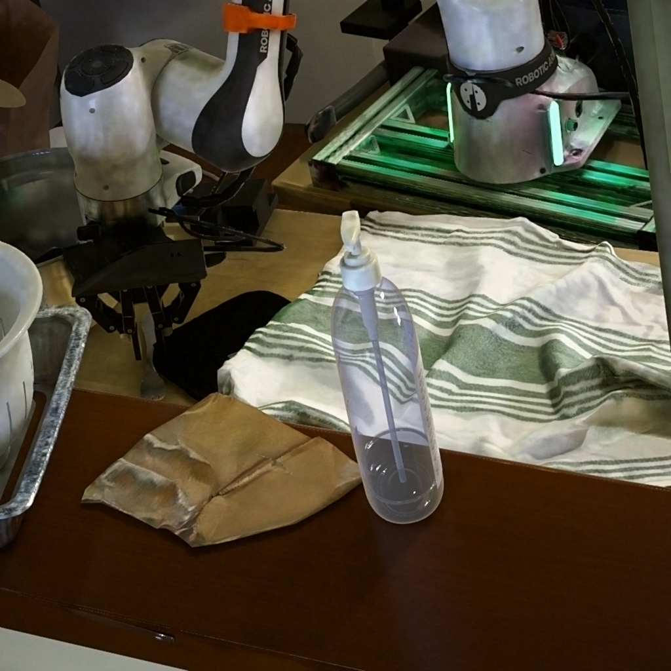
Q: Quick check: how far is the brown crumpled paper at (218, 469) from the foil tray at (57, 352)?
A. 0.24 m B. 0.52 m C. 0.11 m
A: A
Q: Could you estimate how far the clear pump bottle at (377, 365) is from the camera?
A. 0.80 m B. 6.87 m C. 3.35 m D. 1.64 m
A: D
Q: Would you say the surface at (101, 120) is behind the surface at (343, 654), depth-wise, from the camera's view?
A. No B. Yes
A: B
Q: What's the z-distance of the brown crumpled paper at (218, 469) from the camera?
A. 1.23 m B. 1.84 m C. 0.82 m
A: B
Q: Which sits in front relative to the camera, the surface at (633, 208) or the foil tray at (57, 352)?
A. the surface at (633, 208) B. the foil tray at (57, 352)
A: B
Q: How much distance separates the camera from the surface at (248, 337)?
A. 1.43 m B. 0.57 m C. 0.90 m D. 2.26 m
A: D
Q: Which is closest to the camera between the surface at (642, 423) and the surface at (651, 122)?
A. the surface at (651, 122) B. the surface at (642, 423)
A: A
